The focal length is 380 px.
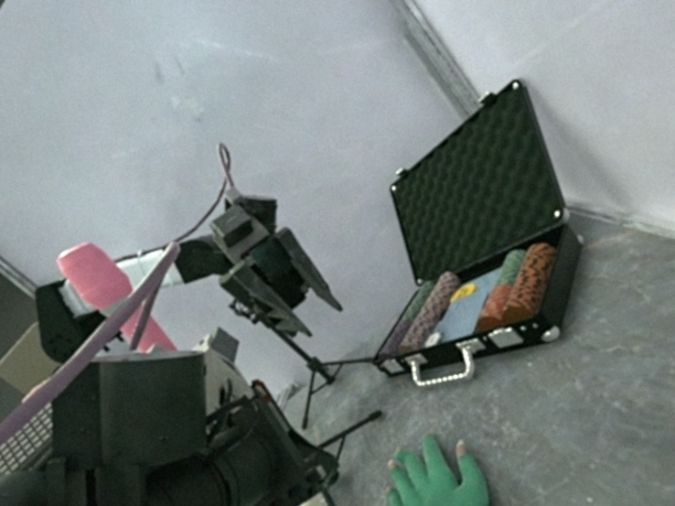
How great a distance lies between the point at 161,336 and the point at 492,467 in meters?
0.377

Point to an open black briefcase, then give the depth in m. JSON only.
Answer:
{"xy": [468, 175], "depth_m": 0.637}

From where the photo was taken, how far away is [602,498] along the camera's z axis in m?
0.219

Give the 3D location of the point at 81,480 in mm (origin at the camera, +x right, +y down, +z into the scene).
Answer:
(-137, 125, 206)

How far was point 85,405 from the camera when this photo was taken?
199 millimetres

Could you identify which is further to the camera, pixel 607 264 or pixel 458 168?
pixel 458 168

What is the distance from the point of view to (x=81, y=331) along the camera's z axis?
611mm

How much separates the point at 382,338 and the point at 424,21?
0.594 metres

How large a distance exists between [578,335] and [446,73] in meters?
0.583

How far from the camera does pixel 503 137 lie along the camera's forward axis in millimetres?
581

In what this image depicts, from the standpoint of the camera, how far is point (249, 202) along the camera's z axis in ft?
1.860

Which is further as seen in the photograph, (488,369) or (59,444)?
(488,369)

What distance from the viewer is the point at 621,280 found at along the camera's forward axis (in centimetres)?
38.1

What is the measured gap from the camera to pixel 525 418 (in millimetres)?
324

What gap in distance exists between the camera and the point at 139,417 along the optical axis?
195 mm

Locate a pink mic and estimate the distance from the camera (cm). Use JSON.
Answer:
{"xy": [100, 283], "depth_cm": 42.0}

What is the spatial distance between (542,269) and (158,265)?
0.417 metres

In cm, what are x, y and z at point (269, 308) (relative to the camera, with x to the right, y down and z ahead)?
(-8.5, 7.9, 51.3)

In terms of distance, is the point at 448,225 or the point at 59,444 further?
the point at 448,225
